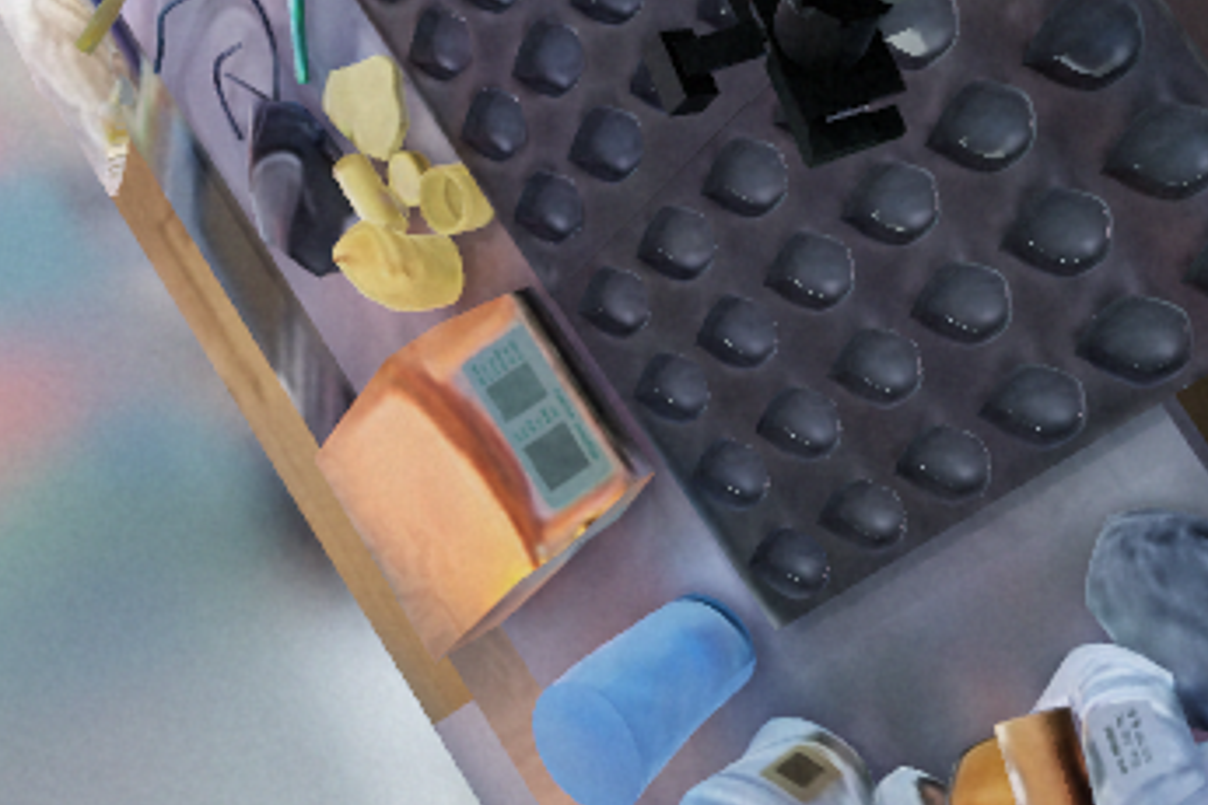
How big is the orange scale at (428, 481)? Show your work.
True size ≈ 27.3 cm
Edge pixels: (401, 350), (550, 573)
Size in pixels = √((550 - 401)² + (573 - 350)²) = 268 px
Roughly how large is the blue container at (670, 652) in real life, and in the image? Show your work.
True size ≈ 23.2 cm
Edge pixels: (556, 783), (719, 602)
Size in pixels = √((719 - 556)² + (783 - 602)²) = 244 px
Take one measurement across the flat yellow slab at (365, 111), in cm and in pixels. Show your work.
True size ≈ 9.6 cm
Edge pixels: (358, 63), (373, 156)
Size in pixels = √((373 - 358)² + (156 - 63)²) = 94 px
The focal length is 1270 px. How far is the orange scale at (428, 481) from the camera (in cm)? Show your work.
Depth = focal length × true size / size in pixels = 1270 × 27.3 / 268 = 129.4 cm
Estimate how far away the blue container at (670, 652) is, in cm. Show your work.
Depth = focal length × true size / size in pixels = 1270 × 23.2 / 244 = 120.8 cm
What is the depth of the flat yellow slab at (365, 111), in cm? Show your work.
Depth = focal length × true size / size in pixels = 1270 × 9.6 / 94 = 129.7 cm
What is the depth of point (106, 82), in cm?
157.1
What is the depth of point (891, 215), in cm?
104.0
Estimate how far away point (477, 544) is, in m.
1.280
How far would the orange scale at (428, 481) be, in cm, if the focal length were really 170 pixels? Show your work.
Depth = focal length × true size / size in pixels = 170 × 27.3 / 268 = 17.3 cm
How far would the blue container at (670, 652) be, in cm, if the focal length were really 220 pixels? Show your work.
Depth = focal length × true size / size in pixels = 220 × 23.2 / 244 = 20.9 cm
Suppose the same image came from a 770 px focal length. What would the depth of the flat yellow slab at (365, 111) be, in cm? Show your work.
Depth = focal length × true size / size in pixels = 770 × 9.6 / 94 = 78.6 cm
